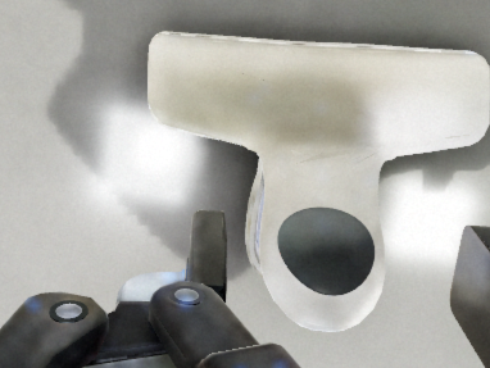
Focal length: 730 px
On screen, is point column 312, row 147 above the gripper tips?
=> Yes
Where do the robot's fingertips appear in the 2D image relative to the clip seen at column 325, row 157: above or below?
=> Below
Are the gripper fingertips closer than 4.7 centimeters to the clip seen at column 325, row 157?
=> Yes
